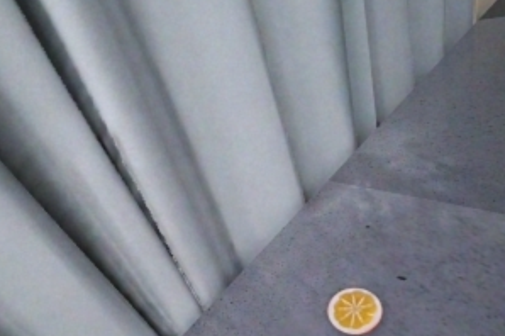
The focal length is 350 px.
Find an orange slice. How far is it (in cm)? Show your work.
Location: (363, 319)
Opposite edges: (327, 312), (382, 312)
Span in the image = 382 - 327 = 55 px
Physical span ≈ 5.5 cm
Depth = focal length · physical span / span in the image = 350 · 5.5 / 55 = 35.0 cm
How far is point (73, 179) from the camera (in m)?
0.313
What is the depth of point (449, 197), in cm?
44.5
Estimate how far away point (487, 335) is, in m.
0.304
